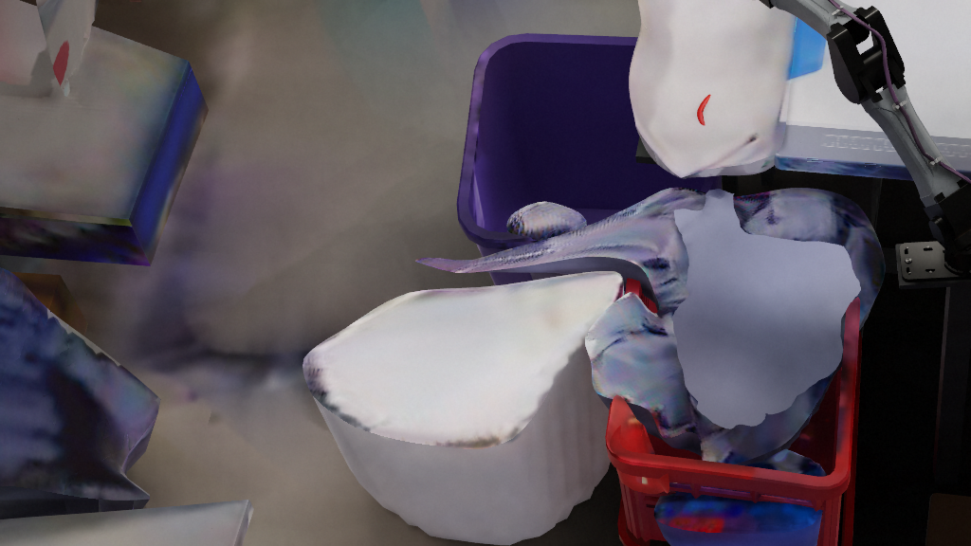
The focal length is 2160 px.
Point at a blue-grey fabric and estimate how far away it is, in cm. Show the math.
Position in the image: (753, 362)
Endpoints: (677, 308), (845, 311)
Apparent size = √((845 - 677)² + (311 - 308)²) = 168 px
Physical size ≈ 27.8 cm
Distance from the camera = focal length · physical size / apparent size = 2160 · 27.8 / 168 = 357.4 cm
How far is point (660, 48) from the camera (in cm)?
382.8
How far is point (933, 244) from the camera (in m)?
3.494
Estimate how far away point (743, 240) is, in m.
3.666
